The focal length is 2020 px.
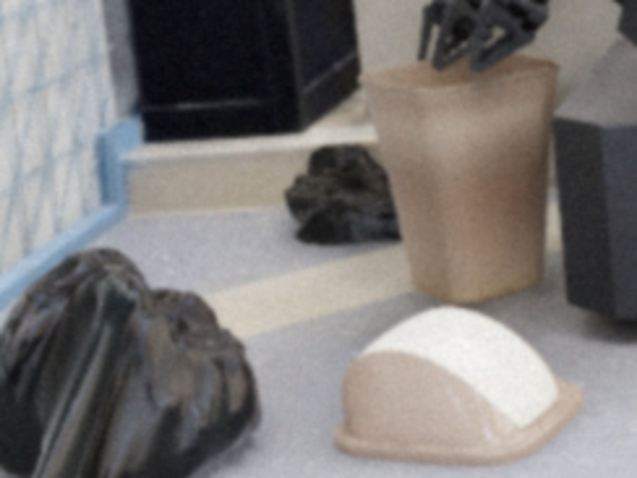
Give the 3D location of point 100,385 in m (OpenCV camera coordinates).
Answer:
(-0.195, 0.131, 1.820)

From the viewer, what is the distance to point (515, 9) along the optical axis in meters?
2.251

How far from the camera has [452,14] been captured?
7.917ft

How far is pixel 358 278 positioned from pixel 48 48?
617 millimetres

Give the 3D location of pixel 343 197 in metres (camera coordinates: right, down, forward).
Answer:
(0.034, -0.057, 2.743)

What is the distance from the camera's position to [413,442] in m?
1.880

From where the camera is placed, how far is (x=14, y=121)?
2.682 meters

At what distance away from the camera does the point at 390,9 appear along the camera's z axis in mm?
2950

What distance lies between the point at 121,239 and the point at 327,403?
2.884ft

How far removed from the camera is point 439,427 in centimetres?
186.9

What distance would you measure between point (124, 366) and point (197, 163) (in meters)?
1.142

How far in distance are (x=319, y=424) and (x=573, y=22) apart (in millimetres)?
1070

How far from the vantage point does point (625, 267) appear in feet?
6.885

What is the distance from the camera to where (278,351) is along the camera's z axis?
2.265 metres
